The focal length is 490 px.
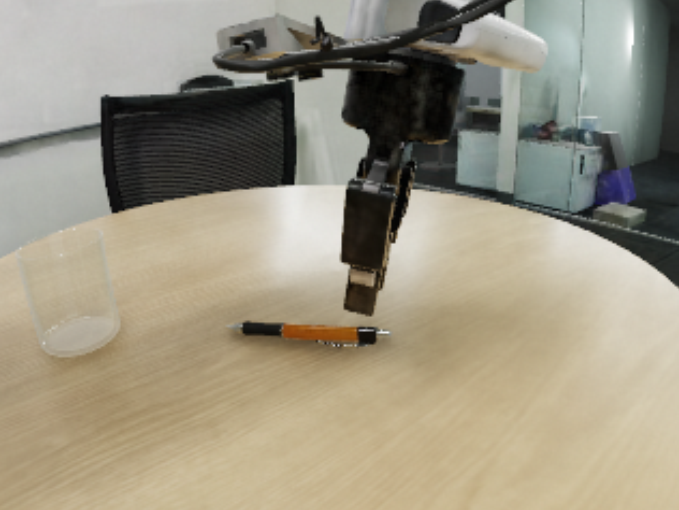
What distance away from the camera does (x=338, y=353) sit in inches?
14.72

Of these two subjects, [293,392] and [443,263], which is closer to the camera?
[293,392]

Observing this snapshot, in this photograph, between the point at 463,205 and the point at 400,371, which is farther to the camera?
the point at 463,205

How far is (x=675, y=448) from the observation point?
9.24 inches

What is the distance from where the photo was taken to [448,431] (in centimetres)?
28.0

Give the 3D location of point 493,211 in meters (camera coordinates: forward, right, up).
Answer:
(0.761, 0.246, 0.071)

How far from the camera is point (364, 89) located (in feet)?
0.938

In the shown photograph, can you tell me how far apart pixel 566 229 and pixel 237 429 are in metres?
0.571

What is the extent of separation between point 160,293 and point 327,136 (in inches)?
62.38

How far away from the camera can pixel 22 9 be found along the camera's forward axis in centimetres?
106.8

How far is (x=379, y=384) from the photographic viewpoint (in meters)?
0.333

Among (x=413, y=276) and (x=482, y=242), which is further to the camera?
(x=482, y=242)

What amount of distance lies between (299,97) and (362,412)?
1.698 m

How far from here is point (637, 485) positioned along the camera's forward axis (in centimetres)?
21.5

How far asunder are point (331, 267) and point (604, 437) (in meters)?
0.350

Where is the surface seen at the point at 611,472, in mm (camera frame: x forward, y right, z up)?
(228, 151, -124)

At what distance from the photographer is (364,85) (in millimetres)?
285

